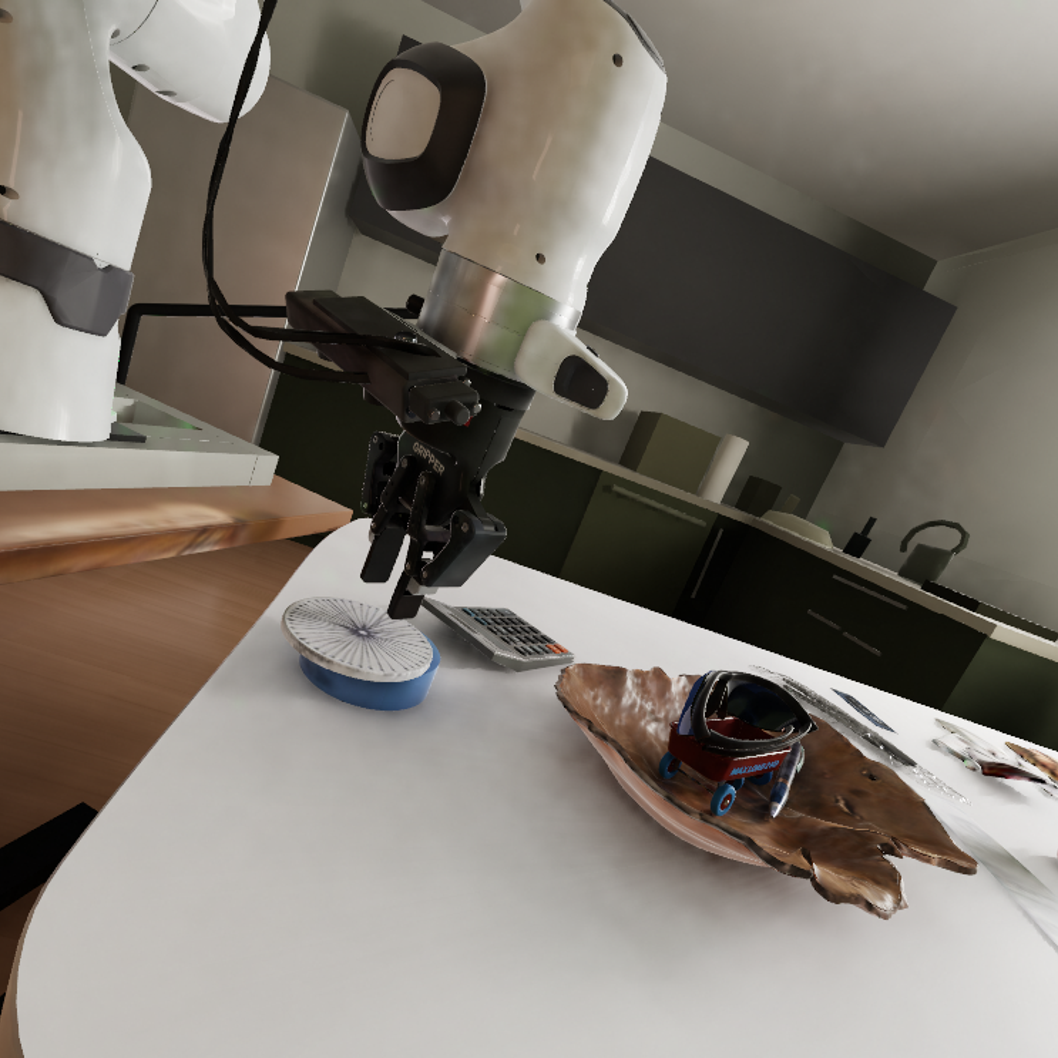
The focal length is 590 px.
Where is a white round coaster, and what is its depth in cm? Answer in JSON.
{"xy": [396, 648], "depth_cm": 39.3}
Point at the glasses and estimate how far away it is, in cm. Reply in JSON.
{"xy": [762, 697], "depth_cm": 44.2}
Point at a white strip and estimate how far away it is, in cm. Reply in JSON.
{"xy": [1015, 877], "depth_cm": 50.2}
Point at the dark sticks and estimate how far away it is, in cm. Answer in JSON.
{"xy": [826, 708], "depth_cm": 74.4}
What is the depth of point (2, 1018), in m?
0.178
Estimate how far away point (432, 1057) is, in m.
0.197
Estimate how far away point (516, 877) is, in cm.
28.8
